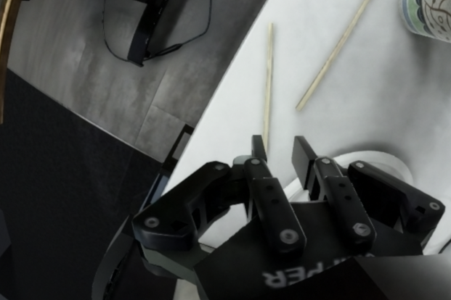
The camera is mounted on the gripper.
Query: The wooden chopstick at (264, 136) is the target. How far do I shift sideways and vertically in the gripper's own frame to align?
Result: 0.002 m right / 0.025 m down
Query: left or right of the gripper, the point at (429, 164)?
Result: right
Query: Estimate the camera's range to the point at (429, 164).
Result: 0.278 m
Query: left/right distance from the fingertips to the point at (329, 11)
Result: 0.066 m right
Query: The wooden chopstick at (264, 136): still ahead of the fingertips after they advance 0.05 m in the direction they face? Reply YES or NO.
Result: YES
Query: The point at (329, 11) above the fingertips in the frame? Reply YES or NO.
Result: YES
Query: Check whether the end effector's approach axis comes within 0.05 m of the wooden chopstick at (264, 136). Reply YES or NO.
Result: YES
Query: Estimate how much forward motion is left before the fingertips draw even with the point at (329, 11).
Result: 0.084 m
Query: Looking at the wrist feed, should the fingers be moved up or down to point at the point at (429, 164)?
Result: down
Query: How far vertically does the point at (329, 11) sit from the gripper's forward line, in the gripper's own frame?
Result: 0.107 m up
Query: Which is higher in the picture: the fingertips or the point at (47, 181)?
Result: the fingertips
